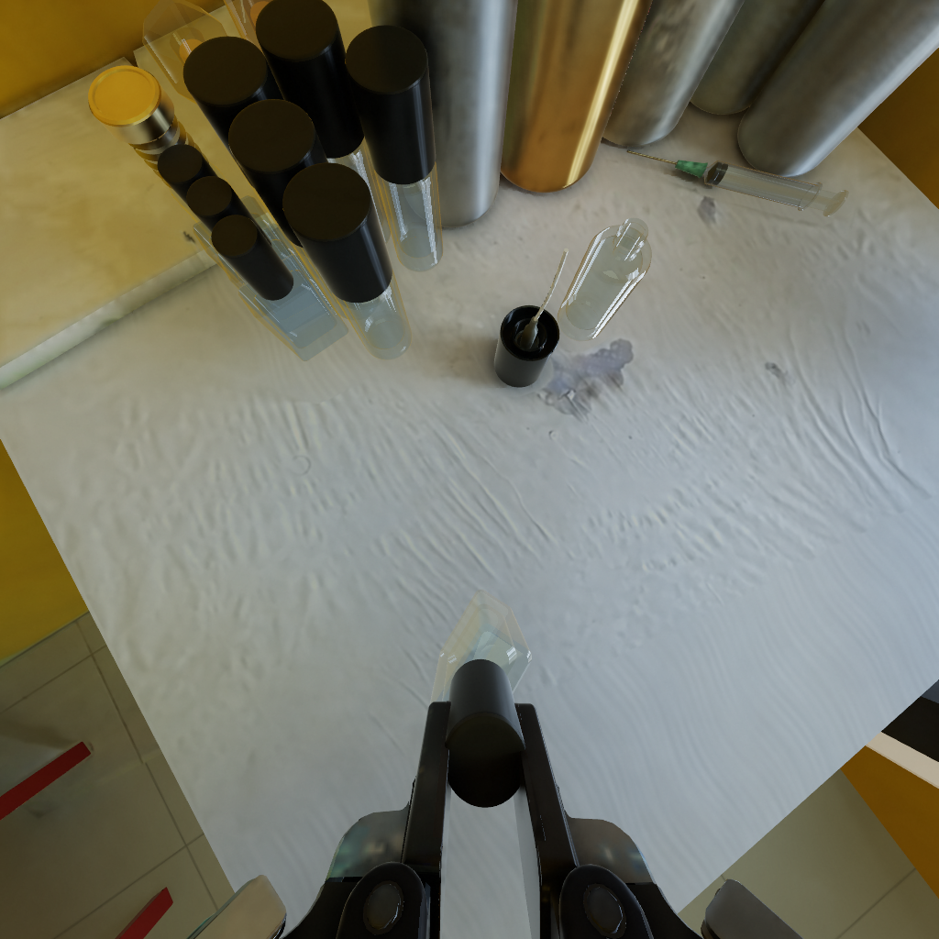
Right now, the black dropper cap at <514, 360> is 0.16 meters from the gripper tips.
